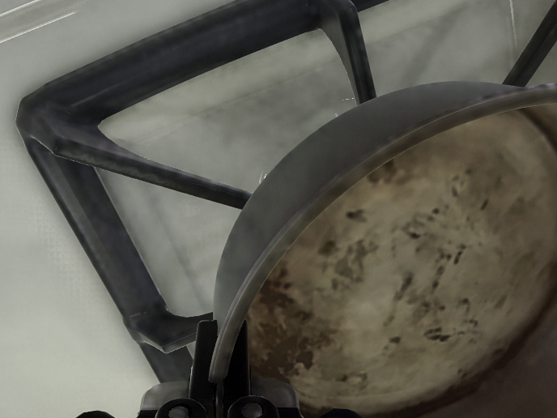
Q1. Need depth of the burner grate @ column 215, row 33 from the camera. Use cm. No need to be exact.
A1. That's 23 centimeters.

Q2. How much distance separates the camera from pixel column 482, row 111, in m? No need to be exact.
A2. About 0.13 meters from the camera.

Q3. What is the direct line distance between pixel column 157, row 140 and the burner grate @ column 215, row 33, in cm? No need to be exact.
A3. It's about 7 centimeters.

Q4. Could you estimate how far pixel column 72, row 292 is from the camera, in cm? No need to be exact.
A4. Roughly 26 centimeters from the viewpoint.

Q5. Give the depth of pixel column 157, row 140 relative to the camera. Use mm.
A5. About 275 millimeters.

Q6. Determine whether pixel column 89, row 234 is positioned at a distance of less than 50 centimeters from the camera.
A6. yes

